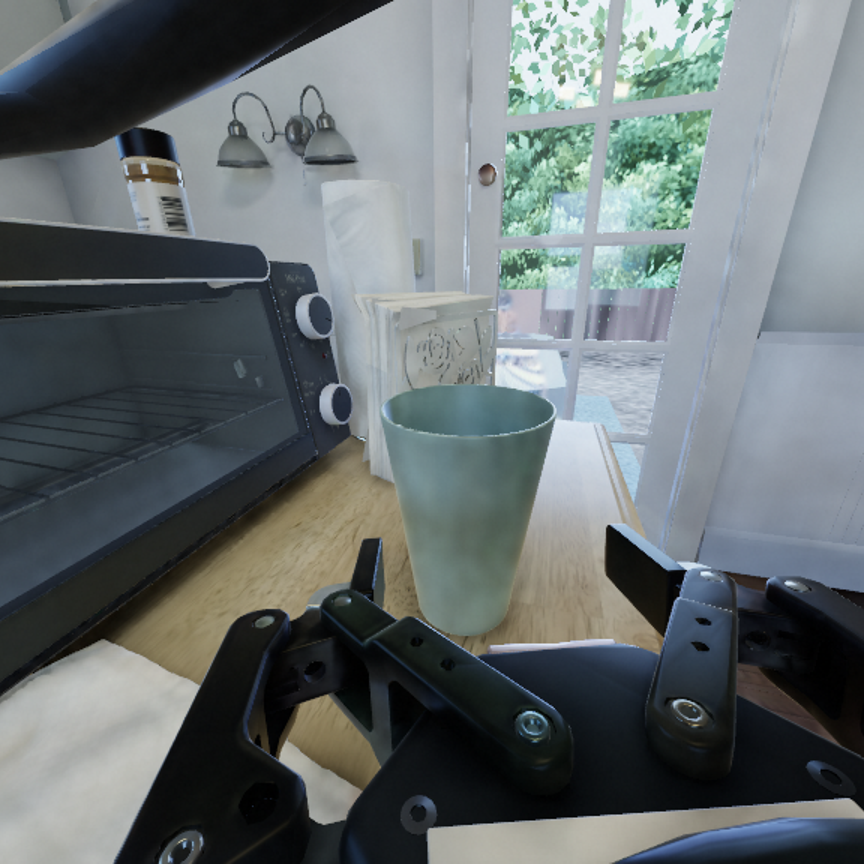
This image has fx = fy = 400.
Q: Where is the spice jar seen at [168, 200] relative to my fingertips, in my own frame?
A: 23.8 cm to the left; 20.9 cm up; 23.1 cm forward.
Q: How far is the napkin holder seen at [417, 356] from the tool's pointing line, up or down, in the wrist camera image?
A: 7.7 cm up.
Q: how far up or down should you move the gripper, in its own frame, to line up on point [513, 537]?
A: 1.4 cm down.
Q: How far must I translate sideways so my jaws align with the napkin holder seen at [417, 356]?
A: 2.4 cm to the left.
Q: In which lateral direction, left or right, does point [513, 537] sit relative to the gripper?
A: Right.
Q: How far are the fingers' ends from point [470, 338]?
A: 28.5 cm.
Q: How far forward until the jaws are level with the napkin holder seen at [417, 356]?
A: 21.3 cm.
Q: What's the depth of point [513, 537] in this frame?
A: 19.8 cm.
